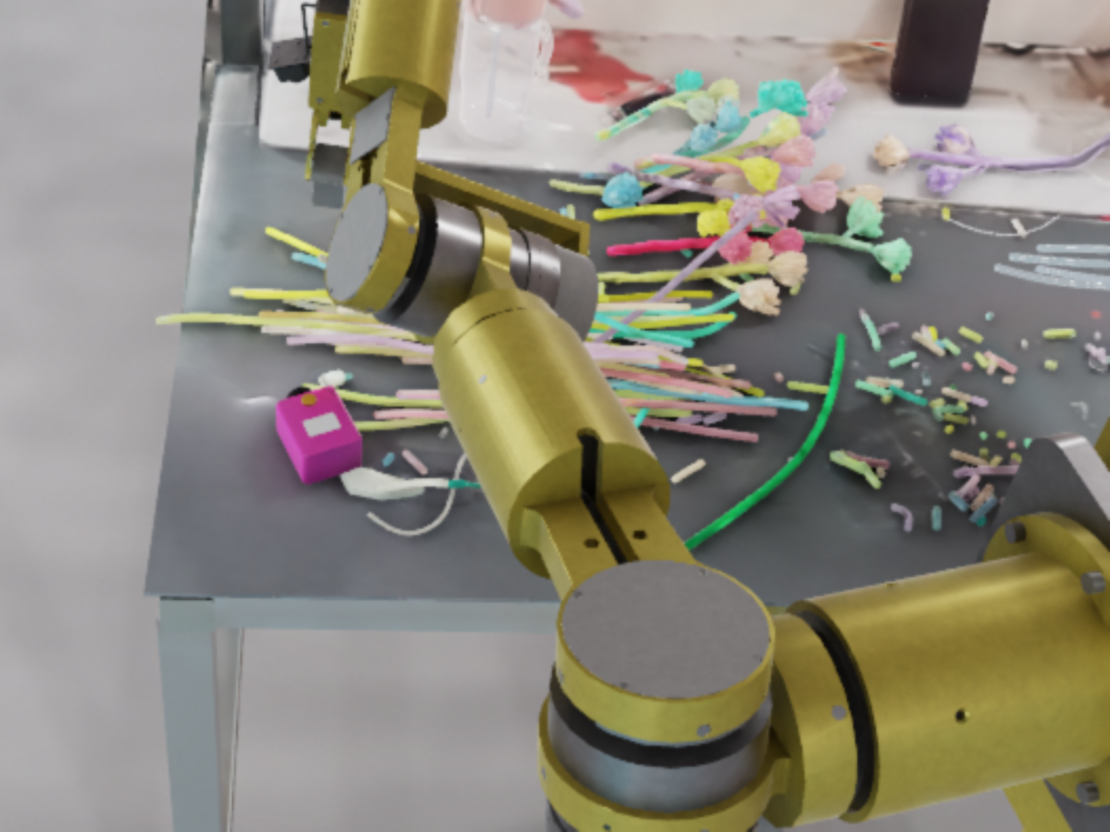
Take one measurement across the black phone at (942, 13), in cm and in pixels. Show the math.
True size: about 8.0 cm
Edge pixels: (904, 6), (985, 21)
Apparent size = sqrt((985 - 904)^2 + (21 - 6)^2) = 82 px
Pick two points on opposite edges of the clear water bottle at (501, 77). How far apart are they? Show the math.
True size: about 8.2 cm
Edge pixels: (459, 74), (547, 81)
Apparent size = sqrt((547 - 459)^2 + (81 - 74)^2) = 88 px
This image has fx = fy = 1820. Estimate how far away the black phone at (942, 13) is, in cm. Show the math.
Distance = focal length * true size / apparent size = 1820 * 8.0 / 82 = 177.6 cm
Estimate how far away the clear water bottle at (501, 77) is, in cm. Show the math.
Distance = focal length * true size / apparent size = 1820 * 8.2 / 88 = 169.6 cm
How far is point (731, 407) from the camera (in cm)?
145.6
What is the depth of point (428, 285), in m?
1.009
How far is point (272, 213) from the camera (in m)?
1.602
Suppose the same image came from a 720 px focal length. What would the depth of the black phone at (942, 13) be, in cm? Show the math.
Distance = focal length * true size / apparent size = 720 * 8.0 / 82 = 70.2 cm
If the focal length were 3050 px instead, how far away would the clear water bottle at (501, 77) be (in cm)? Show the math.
Distance = focal length * true size / apparent size = 3050 * 8.2 / 88 = 284.2 cm
